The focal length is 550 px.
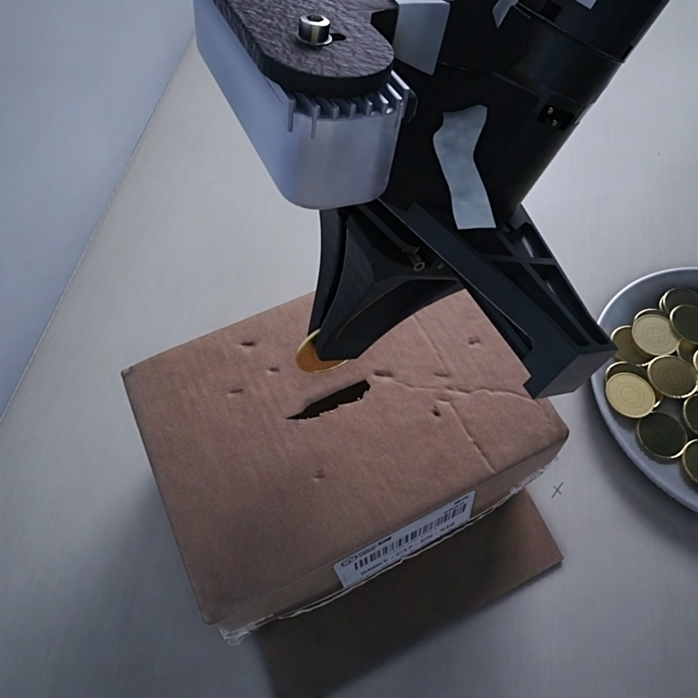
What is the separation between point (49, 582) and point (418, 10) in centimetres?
36.5

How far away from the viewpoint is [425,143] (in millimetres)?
146

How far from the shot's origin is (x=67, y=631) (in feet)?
1.061

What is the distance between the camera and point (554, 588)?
33.7cm

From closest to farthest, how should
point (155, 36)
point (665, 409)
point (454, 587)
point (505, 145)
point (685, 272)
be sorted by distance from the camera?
point (505, 145) → point (454, 587) → point (665, 409) → point (685, 272) → point (155, 36)

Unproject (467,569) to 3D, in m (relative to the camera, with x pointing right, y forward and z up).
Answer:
(0.072, 0.338, -0.135)

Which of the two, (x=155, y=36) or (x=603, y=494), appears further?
(x=155, y=36)

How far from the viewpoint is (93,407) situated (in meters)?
0.388

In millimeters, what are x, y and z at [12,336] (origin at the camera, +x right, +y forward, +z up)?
(-233, 382, 9)

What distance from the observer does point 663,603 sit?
0.334 m

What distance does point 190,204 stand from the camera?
475 mm

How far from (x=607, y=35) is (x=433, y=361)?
0.178 meters

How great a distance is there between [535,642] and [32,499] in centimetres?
32.5

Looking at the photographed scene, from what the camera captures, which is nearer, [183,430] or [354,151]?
[354,151]

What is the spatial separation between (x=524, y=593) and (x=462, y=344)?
0.163m

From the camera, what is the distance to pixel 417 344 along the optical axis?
29.5 centimetres

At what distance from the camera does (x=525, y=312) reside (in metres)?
0.147
